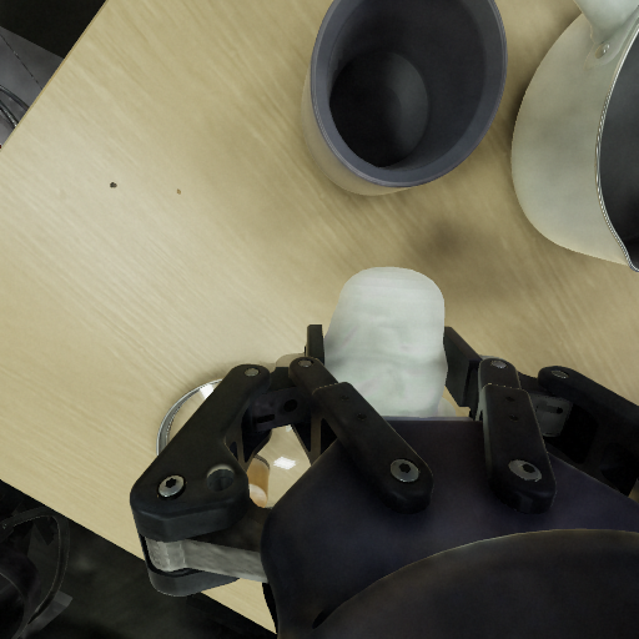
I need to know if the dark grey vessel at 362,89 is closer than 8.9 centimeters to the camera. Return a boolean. False
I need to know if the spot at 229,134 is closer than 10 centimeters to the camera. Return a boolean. False
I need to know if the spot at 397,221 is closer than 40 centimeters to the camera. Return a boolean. True
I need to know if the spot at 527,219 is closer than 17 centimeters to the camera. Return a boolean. False
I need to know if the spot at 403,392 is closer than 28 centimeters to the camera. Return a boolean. True
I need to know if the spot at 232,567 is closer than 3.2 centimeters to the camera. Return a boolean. False
